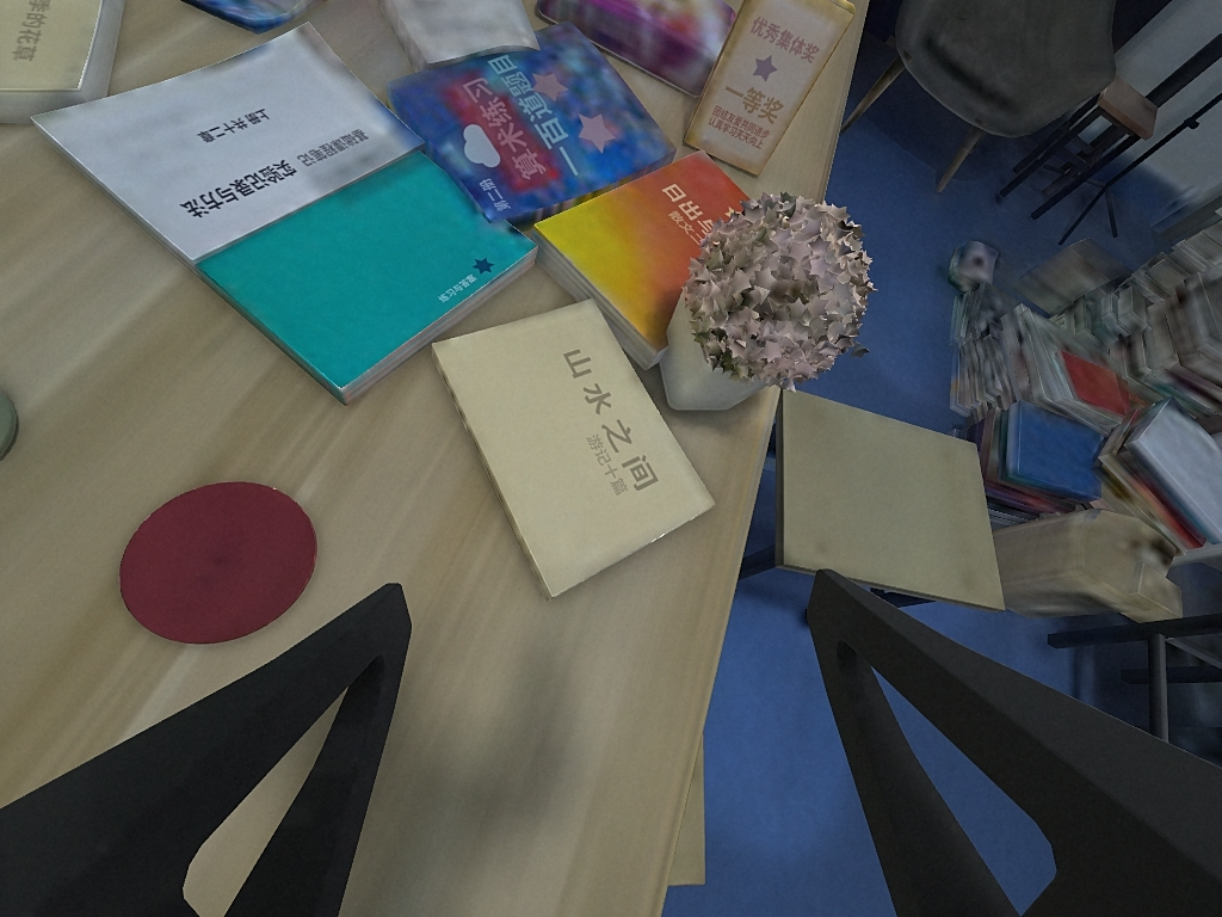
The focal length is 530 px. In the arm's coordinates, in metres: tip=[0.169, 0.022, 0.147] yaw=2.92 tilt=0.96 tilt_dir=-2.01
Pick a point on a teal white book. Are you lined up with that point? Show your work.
Teal white book: pixel (388, 226)
Where the gripper would land if it went straight down: (493, 657)
Gap right in the image ≈ -0.099 m
Gap up in the image ≈ 0.299 m
Image right, in the arm's axes = (cos(yaw), sin(yaw)) = (cos(2.92), sin(2.92)) = (-0.976, 0.220)
Image up, in the arm's axes = (-sin(yaw), cos(yaw)) = (-0.220, -0.976)
Move = gap right * image right + gap up * image up = -0.099 * (-0.976, 0.220) + 0.299 * (-0.220, -0.976) = (0.031, -0.314) m
New position = tip + move = (0.169, 0.022) + (0.031, -0.314) = (0.200, -0.292) m
Distance to move = sqrt(0.031^2 + (-0.314)^2) = 0.316 m
Lined up (within 0.02 m)? 0.316 >= 0.02, so no
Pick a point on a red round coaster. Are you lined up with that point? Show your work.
Red round coaster: pixel (202, 572)
Where the gripper would land if it went straight down: (493, 657)
Gap right in the image ≈ -0.158 m
Gap up in the image ≈ 0.043 m
Image right, in the arm's axes = (cos(yaw), sin(yaw)) = (cos(2.92), sin(2.92)) = (-0.976, 0.220)
Image up, in the arm's axes = (-sin(yaw), cos(yaw)) = (-0.220, -0.976)
Move = gap right * image right + gap up * image up = -0.158 * (-0.976, 0.220) + 0.043 * (-0.220, -0.976) = (0.145, -0.077) m
New position = tip + move = (0.169, 0.022) + (0.145, -0.077) = (0.314, -0.055) m
Distance to move = sqrt(0.145^2 + (-0.077)^2) = 0.164 m
Lined up (within 0.02 m)? 0.164 >= 0.02, so no
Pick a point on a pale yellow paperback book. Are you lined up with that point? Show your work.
Pale yellow paperback book: pixel (587, 447)
Where the gripper would land if it went straight down: (493, 657)
Gap right in the image ≈ 0.055 m
Gap up in the image ≈ 0.139 m
Image right, in the arm's axes = (cos(yaw), sin(yaw)) = (cos(2.92), sin(2.92)) = (-0.976, 0.220)
Image up, in the arm's axes = (-sin(yaw), cos(yaw)) = (-0.220, -0.976)
Move = gap right * image right + gap up * image up = 0.055 * (-0.976, 0.220) + 0.139 * (-0.220, -0.976) = (-0.084, -0.124) m
New position = tip + move = (0.169, 0.022) + (-0.084, -0.124) = (0.085, -0.102) m
Distance to move = sqrt((-0.084)^2 + (-0.124)^2) = 0.150 m
Lined up (within 0.02 m)? 0.150 >= 0.02, so no
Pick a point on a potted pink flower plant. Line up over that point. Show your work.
Potted pink flower plant: pixel (750, 324)
Where the gripper would land if it went straight down: (493, 657)
Gap right in the image ≈ 0.124 m
Gap up in the image ≈ 0.179 m
Image right, in the arm's axes = (cos(yaw), sin(yaw)) = (cos(2.92), sin(2.92)) = (-0.976, 0.220)
Image up, in the arm's axes = (-sin(yaw), cos(yaw)) = (-0.220, -0.976)
Move = gap right * image right + gap up * image up = 0.124 * (-0.976, 0.220) + 0.179 * (-0.220, -0.976) = (-0.160, -0.147) m
New position = tip + move = (0.169, 0.022) + (-0.160, -0.147) = (0.009, -0.125) m
Distance to move = sqrt((-0.160)^2 + (-0.147)^2) = 0.217 m
Lined up already (within 0.02 m)? 0.217 >= 0.02, so no
